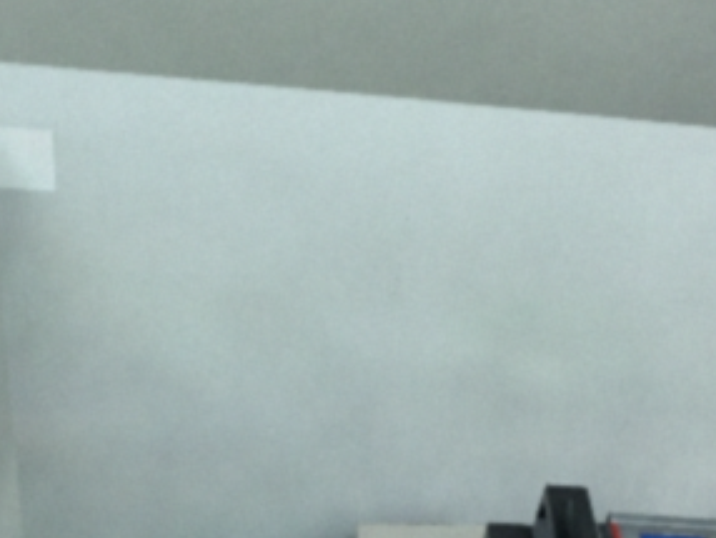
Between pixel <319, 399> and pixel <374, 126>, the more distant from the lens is pixel <319, 399>.
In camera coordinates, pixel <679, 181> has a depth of 84.5 cm.
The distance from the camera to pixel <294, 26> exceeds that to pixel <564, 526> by 83.0 cm.
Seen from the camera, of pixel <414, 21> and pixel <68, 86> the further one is pixel <414, 21>.
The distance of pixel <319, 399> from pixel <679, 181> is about 35.8 cm.
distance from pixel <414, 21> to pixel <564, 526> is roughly 101.7 cm
